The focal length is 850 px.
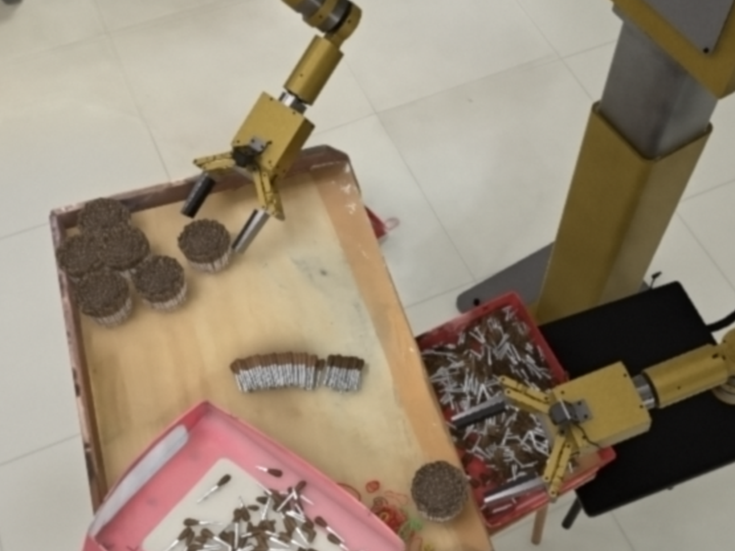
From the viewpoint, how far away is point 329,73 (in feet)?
4.16

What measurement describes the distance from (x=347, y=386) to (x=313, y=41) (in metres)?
0.50

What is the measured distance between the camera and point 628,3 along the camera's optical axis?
48.71 inches

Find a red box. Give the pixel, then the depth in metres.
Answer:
(453, 326), 1.412 metres

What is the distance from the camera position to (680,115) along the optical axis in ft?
4.33

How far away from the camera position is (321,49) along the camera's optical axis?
125.1 centimetres

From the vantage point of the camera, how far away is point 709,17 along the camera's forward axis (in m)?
1.10

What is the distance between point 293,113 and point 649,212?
0.70 m

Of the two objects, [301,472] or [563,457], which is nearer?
[563,457]

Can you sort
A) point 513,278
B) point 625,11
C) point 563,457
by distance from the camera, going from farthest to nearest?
point 513,278 > point 625,11 > point 563,457

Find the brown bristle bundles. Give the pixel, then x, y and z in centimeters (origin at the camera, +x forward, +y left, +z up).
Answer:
(77,248), at (127.8, 42.0, 3.8)

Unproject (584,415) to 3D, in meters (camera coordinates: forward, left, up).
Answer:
(0.984, -0.258, -0.166)

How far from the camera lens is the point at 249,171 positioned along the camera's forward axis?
1.27 m

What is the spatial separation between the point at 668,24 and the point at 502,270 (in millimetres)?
1011

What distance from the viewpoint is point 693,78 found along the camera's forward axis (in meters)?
1.25

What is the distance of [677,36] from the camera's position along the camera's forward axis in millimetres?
1176

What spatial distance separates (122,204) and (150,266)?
0.417 ft

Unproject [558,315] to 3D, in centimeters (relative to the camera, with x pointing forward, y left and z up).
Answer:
(193.2, -44.2, -9.3)

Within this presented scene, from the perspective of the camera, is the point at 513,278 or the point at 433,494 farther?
the point at 513,278

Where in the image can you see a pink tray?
(122, 542)
